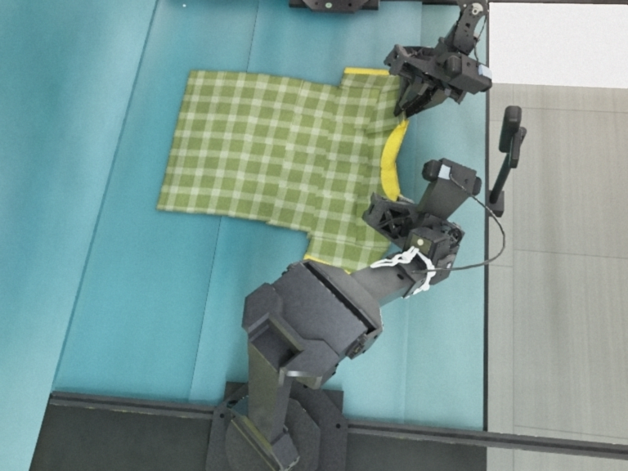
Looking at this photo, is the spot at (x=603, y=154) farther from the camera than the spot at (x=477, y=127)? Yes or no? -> Yes
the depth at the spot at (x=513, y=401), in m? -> 1.60 meters
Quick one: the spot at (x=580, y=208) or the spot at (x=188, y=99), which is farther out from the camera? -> The spot at (x=580, y=208)
